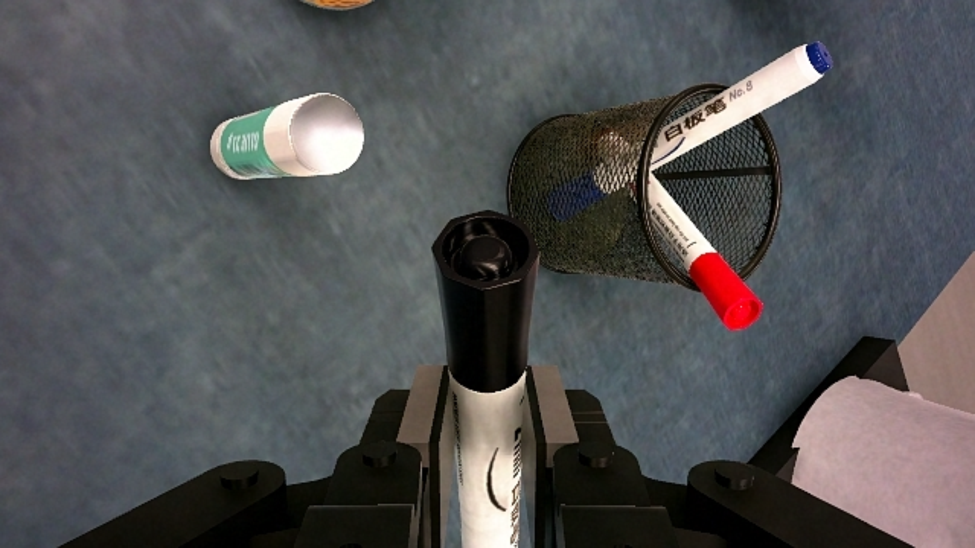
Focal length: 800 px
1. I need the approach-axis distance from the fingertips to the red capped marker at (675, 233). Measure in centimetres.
around 19.7 cm
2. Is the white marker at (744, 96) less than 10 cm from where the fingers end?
no
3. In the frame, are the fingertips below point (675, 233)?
yes
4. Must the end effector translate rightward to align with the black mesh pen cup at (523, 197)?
yes
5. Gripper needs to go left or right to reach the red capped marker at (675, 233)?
right
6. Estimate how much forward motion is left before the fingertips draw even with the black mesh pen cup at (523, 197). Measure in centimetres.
around 24.4 cm
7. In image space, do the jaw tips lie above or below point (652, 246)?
below
